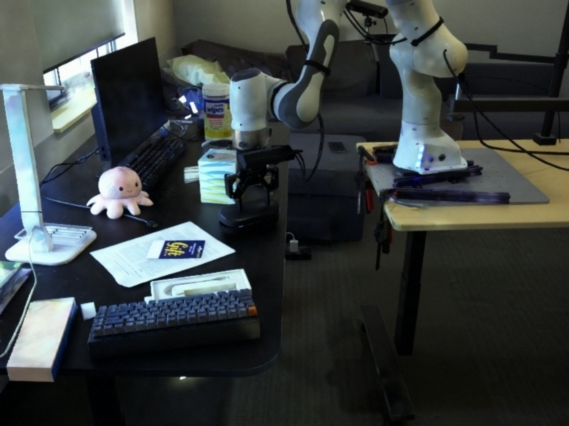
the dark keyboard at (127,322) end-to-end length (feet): 1.0
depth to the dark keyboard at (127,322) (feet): 3.4
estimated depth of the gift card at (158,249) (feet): 4.6
